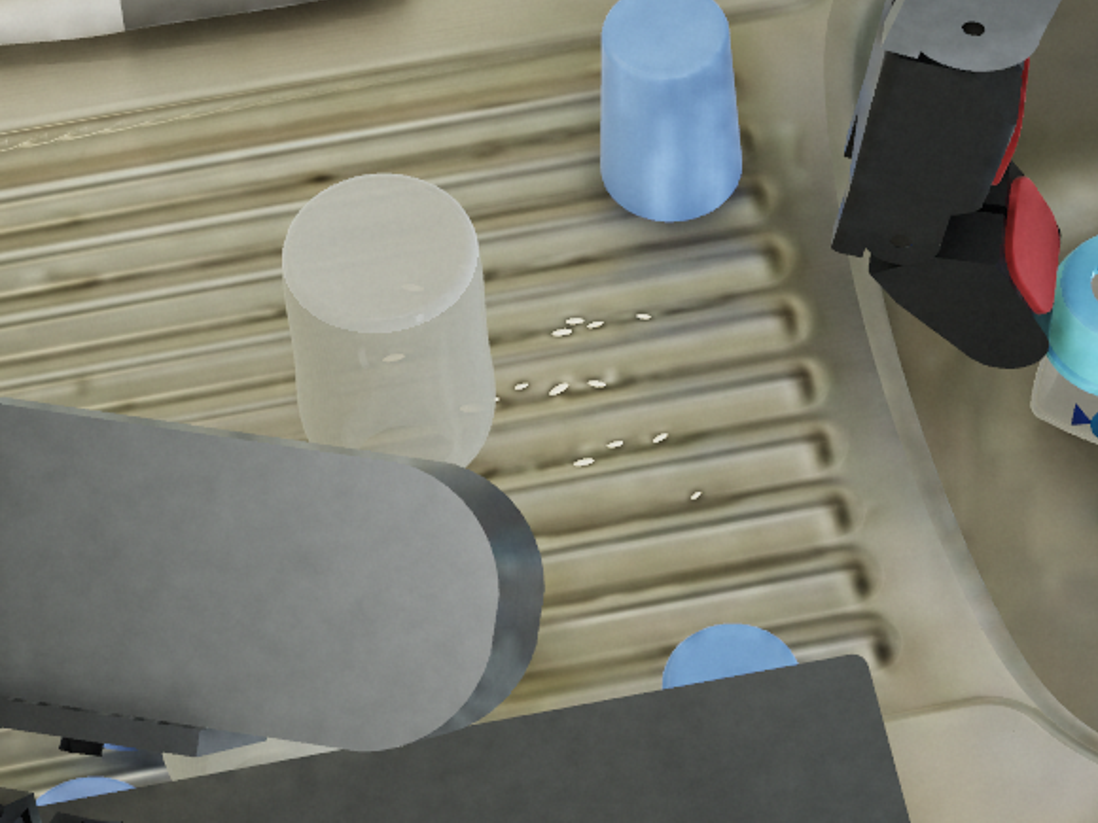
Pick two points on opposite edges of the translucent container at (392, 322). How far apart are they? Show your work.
Actual size ≈ 5.4 cm
Edges: (289, 334), (486, 312)
Size in the image = sqrt((486 - 289)^2 + (334 - 312)^2) = 198 px
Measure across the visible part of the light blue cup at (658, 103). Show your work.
Actual size ≈ 3.9 cm
Edges: (602, 103), (736, 103)
Size in the image = 736 - 602 = 134 px
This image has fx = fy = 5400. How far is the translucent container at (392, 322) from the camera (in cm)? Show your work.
Distance from the camera = focal length * actual size / size in the image = 5400 * 5.4 / 198 = 147.3 cm
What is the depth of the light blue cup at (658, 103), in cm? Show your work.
Distance from the camera = focal length * actual size / size in the image = 5400 * 3.9 / 134 = 157.2 cm
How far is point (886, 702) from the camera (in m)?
1.491
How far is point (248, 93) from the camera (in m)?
1.624
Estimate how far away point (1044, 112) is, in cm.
175.8
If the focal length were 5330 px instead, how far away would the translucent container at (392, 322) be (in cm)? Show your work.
Distance from the camera = focal length * actual size / size in the image = 5330 * 5.4 / 198 = 145.4 cm
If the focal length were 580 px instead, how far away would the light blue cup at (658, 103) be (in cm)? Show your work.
Distance from the camera = focal length * actual size / size in the image = 580 * 3.9 / 134 = 16.9 cm
